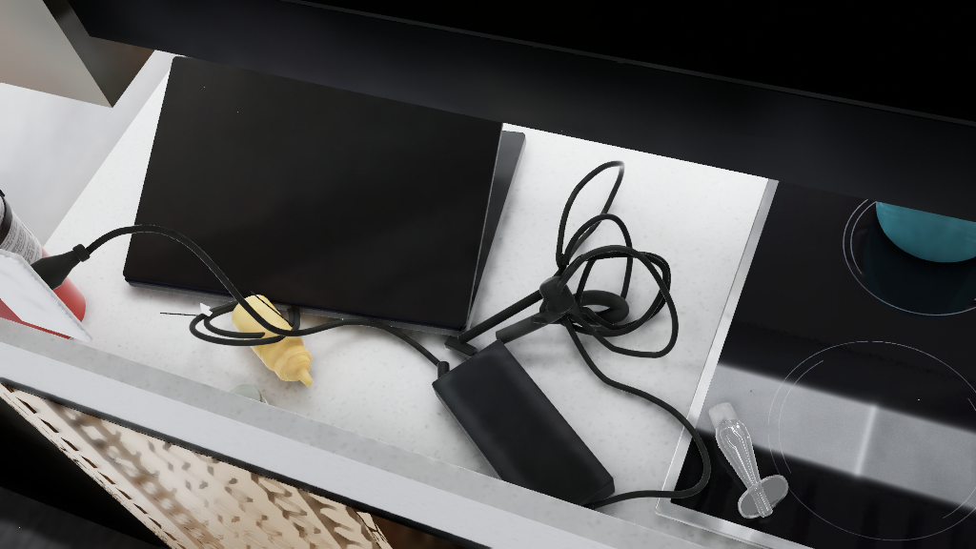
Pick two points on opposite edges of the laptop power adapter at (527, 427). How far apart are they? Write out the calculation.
Actual size ~ 7.4 cm
Edge pixels: (485, 462), (554, 406)
Apparent size = sqrt((554 - 485)**2 + (462 - 406)**2) = 89 px
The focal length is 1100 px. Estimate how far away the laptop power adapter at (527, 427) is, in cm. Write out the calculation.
Depth = focal length * actual size / apparent size = 1100 * 7.4 / 89 = 91.5 cm
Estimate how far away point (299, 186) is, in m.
1.057
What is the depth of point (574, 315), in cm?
96.4
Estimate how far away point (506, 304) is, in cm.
101.9
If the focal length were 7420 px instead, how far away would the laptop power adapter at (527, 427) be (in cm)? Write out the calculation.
Depth = focal length * actual size / apparent size = 7420 * 7.4 / 89 = 616.9 cm
